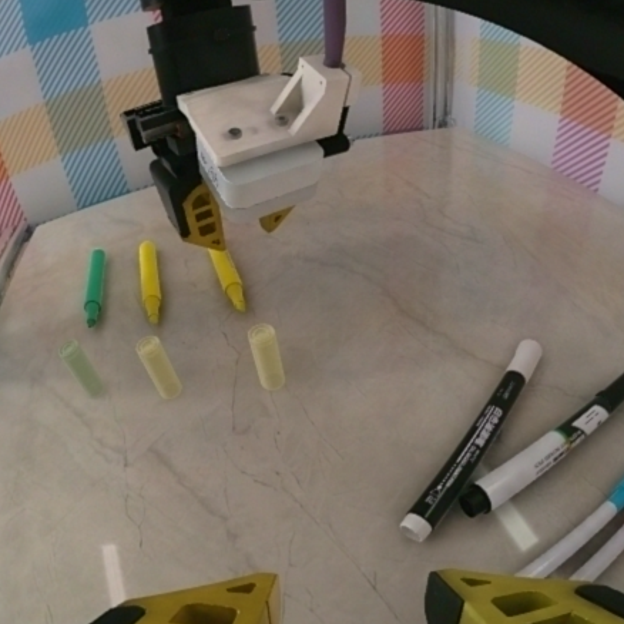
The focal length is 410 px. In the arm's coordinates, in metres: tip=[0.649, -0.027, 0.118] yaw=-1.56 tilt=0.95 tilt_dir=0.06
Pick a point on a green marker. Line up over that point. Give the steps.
Green marker: at (93, 288)
Spot straight below the gripper: (355, 620)
Error right in the image ≈ -0.211 m
Error up in the image ≈ 0.231 m
Image right, in the arm's axes = (cos(yaw), sin(yaw)) = (cos(-1.56), sin(-1.56)) = (0.011, -1.000)
Image up, in the arm's axes = (-sin(yaw), cos(yaw)) = (1.000, 0.011)
Move = error right * image right + error up * image up = -0.211 * (0.011, -1.000) + 0.231 * (1.000, 0.011) = (0.229, 0.214) m
Goal = tip + move = (0.649, -0.027) + (0.229, 0.214) = (0.878, 0.187) m
Length of the move = sqrt(0.229^2 + 0.214^2) = 0.313 m
Lined up before moving (within 0.02 m)? 0.313 >= 0.02, so no
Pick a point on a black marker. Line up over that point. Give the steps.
Black marker: at (506, 396)
Spot straight below the gripper: (355, 620)
Error right in the image ≈ 0.088 m
Error up in the image ≈ 0.105 m
Image right, in the arm's axes = (cos(yaw), sin(yaw)) = (cos(-1.56), sin(-1.56)) = (0.011, -1.000)
Image up, in the arm's axes = (-sin(yaw), cos(yaw)) = (1.000, 0.011)
Move = error right * image right + error up * image up = 0.088 * (0.011, -1.000) + 0.105 * (1.000, 0.011) = (0.106, -0.087) m
Goal = tip + move = (0.649, -0.027) + (0.106, -0.087) = (0.755, -0.114) m
Length of the move = sqrt(0.106^2 + (-0.087)^2) = 0.137 m
Lined up before moving (within 0.02 m)? 0.137 >= 0.02, so no
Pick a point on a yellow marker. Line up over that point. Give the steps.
Yellow marker: at (148, 284)
Spot straight below the gripper: (355, 620)
Error right in the image ≈ -0.153 m
Error up in the image ≈ 0.230 m
Image right, in the arm's axes = (cos(yaw), sin(yaw)) = (cos(-1.56), sin(-1.56)) = (0.011, -1.000)
Image up, in the arm's axes = (-sin(yaw), cos(yaw)) = (1.000, 0.011)
Move = error right * image right + error up * image up = -0.153 * (0.011, -1.000) + 0.230 * (1.000, 0.011) = (0.228, 0.156) m
Goal = tip + move = (0.649, -0.027) + (0.228, 0.156) = (0.877, 0.129) m
Length of the move = sqrt(0.228^2 + 0.156^2) = 0.276 m
Lined up before moving (within 0.02 m)? 0.276 >= 0.02, so no
